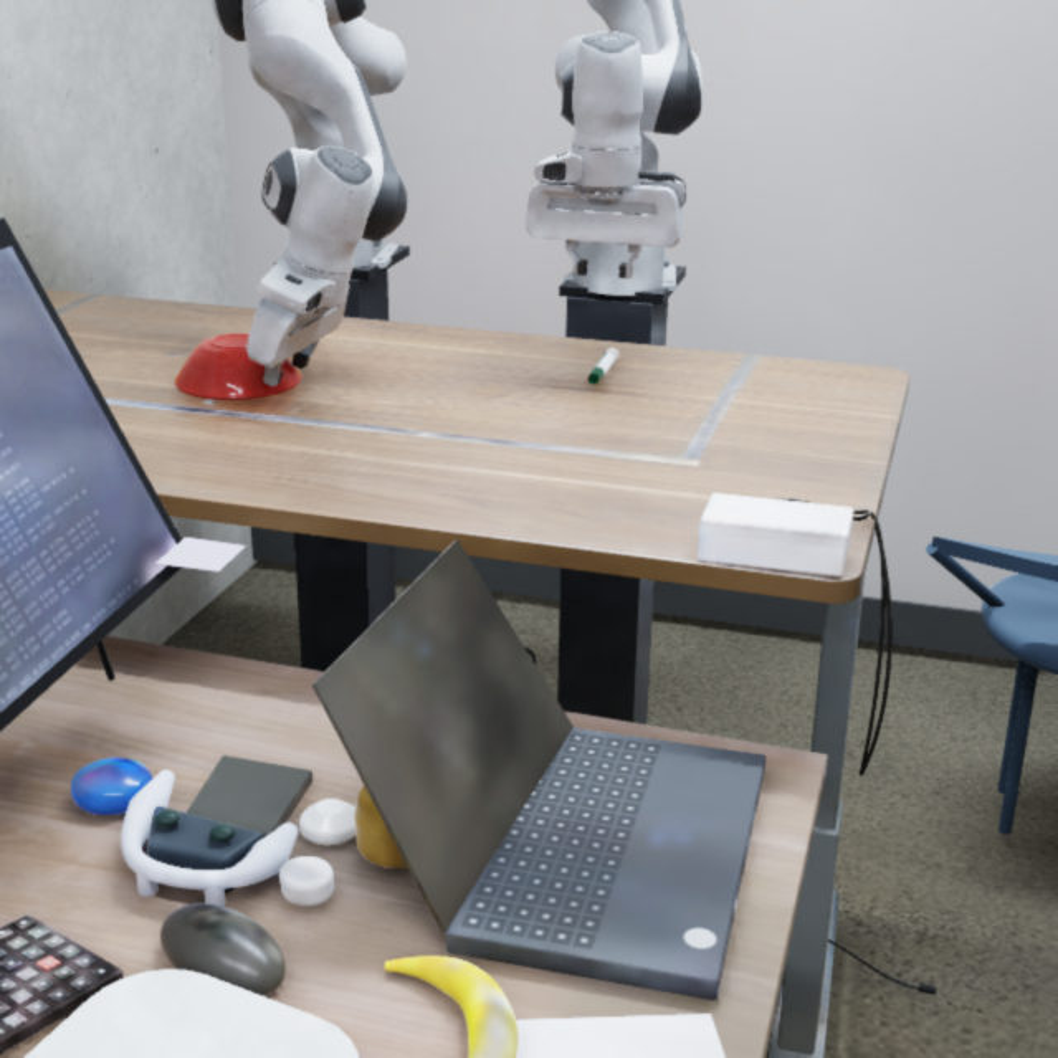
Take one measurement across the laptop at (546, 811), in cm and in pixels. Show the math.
True span ≈ 38.1 cm
Opposite edges: (334, 662), (729, 940)
Span in the image = sqrt((729 - 334)^2 + (940 - 662)^2) = 483 px
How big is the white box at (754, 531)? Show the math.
True span ≈ 14.1 cm
Opposite edges: (699, 525), (849, 542)
Span in the image = sqrt((849 - 699)^2 + (542 - 525)^2) = 151 px
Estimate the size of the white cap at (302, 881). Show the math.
True span ≈ 4.3 cm
Opposite edges: (279, 881), (333, 881)
Span in the image = 333 - 279 = 54 px
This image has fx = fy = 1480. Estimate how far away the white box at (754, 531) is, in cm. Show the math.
Depth = focal length * true span / span in the image = 1480 * 14.1 / 151 = 138.2 cm
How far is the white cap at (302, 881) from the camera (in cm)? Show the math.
Depth = focal length * true span / span in the image = 1480 * 4.3 / 54 = 117.9 cm
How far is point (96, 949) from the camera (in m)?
1.158
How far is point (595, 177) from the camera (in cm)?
183.9
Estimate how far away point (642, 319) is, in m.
2.361
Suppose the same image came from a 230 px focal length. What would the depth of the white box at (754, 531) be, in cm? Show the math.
Depth = focal length * true span / span in the image = 230 * 14.1 / 151 = 21.5 cm
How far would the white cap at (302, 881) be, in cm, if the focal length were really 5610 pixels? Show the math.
Depth = focal length * true span / span in the image = 5610 * 4.3 / 54 = 446.7 cm
